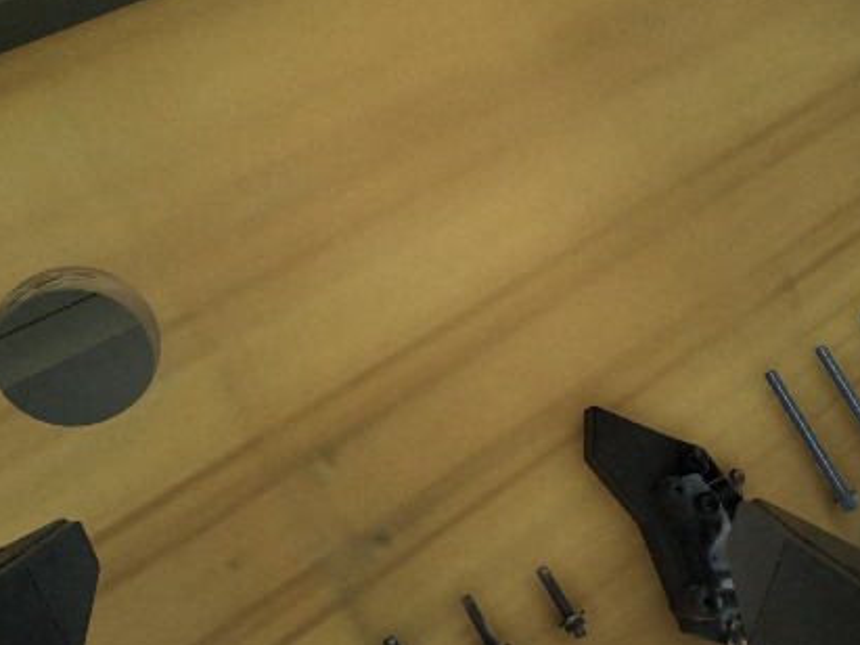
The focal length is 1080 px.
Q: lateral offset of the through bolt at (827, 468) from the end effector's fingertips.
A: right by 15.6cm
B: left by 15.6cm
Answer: A
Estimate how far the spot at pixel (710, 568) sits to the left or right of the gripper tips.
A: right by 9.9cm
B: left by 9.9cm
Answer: A
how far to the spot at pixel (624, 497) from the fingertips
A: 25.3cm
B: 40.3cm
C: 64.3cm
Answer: A
